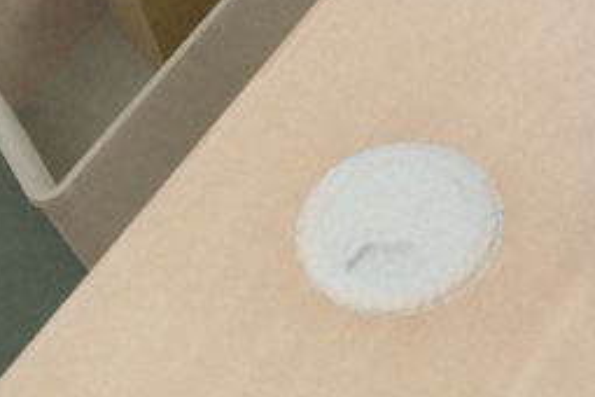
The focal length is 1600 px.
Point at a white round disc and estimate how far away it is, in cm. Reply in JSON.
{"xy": [395, 248], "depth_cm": 57.1}
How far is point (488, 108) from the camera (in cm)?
60.5
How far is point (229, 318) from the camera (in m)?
0.572
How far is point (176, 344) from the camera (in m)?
0.570
